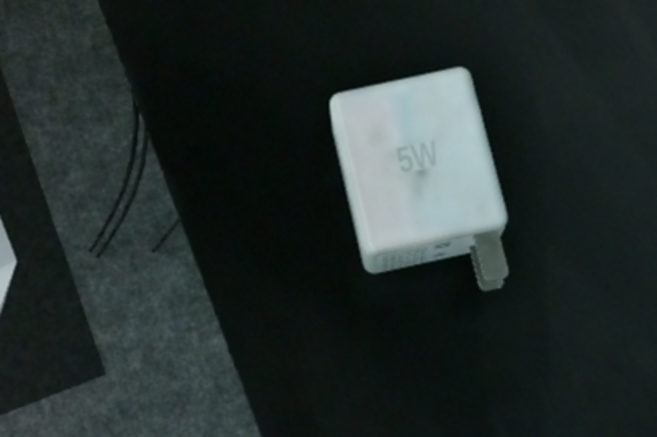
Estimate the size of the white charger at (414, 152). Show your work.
Physical size ~ 5.5 cm
Edge pixels: (398, 80), (439, 259)
Size in pixels = sqrt((439 - 398)**2 + (259 - 80)**2) = 184 px
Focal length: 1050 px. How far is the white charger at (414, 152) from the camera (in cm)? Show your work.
Depth = focal length * physical size / size in pixels = 1050 * 5.5 / 184 = 31.4 cm
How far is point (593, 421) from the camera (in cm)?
32.0
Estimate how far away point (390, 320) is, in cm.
32.7
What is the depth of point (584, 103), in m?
0.340
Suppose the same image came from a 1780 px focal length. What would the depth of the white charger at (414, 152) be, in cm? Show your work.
Depth = focal length * physical size / size in pixels = 1780 * 5.5 / 184 = 53.2 cm
